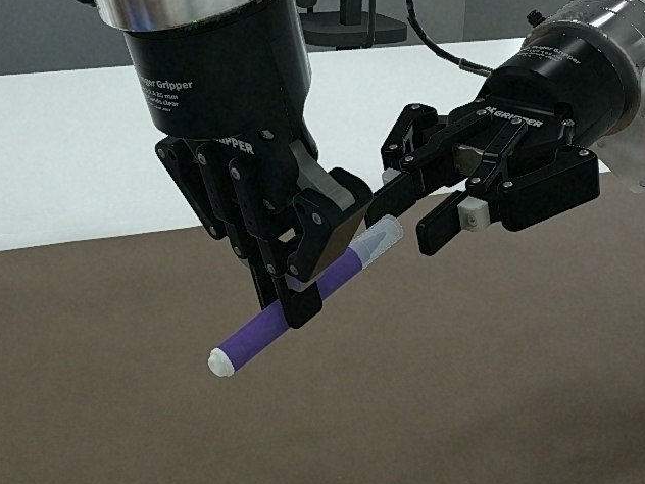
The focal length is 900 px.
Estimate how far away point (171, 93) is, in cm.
36.9
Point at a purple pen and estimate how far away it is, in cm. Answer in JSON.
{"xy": [241, 345], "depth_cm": 44.3}
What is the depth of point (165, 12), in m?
0.339
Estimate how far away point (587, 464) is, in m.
0.588
